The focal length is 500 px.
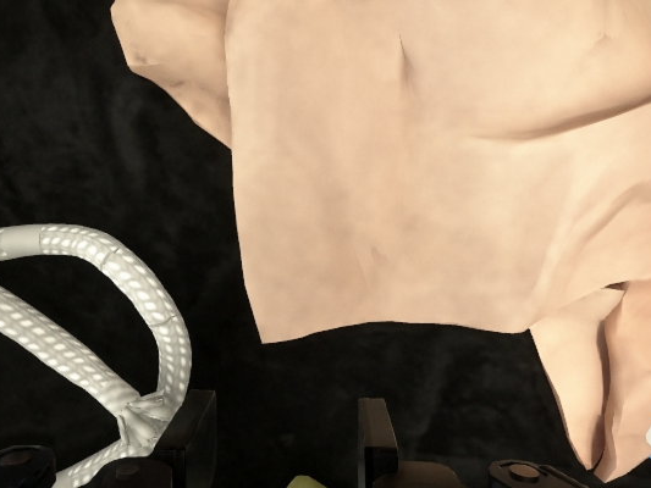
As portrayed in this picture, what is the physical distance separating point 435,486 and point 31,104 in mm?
211

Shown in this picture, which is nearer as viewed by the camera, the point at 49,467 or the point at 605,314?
the point at 49,467

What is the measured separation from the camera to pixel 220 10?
0.178 meters

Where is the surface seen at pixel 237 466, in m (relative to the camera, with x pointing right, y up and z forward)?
(-0.039, -0.098, 0.219)

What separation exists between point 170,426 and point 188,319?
10.3 centimetres

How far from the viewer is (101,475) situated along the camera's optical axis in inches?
3.88

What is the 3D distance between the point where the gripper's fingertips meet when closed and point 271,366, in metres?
0.074

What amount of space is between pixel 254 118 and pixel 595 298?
0.143 metres

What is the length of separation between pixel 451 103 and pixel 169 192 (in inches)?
4.65

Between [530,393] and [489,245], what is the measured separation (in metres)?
0.075

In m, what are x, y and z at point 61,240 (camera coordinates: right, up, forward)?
(-0.105, 0.001, 0.197)

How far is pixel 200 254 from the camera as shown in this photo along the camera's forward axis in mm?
209

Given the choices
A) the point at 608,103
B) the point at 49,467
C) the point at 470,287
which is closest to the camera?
the point at 49,467

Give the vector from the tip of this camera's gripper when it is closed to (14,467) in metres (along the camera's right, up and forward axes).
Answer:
(-0.043, 0.012, -0.055)

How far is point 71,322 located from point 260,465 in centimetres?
10.3

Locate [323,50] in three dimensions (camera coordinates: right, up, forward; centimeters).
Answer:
(-0.1, 6.7, 17.4)

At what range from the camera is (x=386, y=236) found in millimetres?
206

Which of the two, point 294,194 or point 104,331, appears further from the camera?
point 104,331

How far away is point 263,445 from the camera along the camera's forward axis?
216 millimetres

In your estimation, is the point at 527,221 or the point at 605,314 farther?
the point at 605,314

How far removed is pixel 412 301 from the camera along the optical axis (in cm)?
20.4

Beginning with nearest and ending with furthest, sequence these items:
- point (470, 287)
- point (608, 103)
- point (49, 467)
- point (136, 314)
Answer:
point (49, 467)
point (608, 103)
point (470, 287)
point (136, 314)

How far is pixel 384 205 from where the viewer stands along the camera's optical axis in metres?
0.203

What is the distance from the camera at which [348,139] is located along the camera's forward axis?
19.0cm

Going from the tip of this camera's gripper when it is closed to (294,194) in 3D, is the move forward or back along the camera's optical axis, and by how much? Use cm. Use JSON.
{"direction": "forward", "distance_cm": 5.3}

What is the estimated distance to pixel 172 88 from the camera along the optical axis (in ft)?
0.645

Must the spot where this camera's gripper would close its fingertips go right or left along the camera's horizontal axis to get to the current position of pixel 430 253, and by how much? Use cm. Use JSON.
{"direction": "right", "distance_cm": 5.2}
